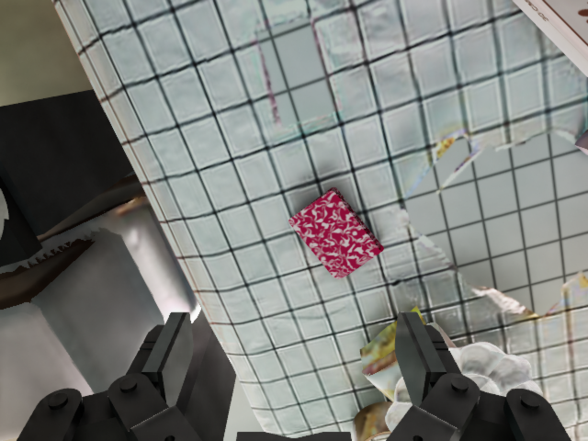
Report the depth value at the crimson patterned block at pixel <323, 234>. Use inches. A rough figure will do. Roughly 17 in
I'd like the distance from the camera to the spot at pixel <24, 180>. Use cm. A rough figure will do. Roughly 45 cm
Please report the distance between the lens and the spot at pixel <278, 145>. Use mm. Roughly 413 mm
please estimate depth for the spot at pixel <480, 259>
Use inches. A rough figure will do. Roughly 18 in
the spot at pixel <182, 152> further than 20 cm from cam Yes
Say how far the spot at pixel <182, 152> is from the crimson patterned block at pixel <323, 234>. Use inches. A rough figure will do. Roughly 7 in
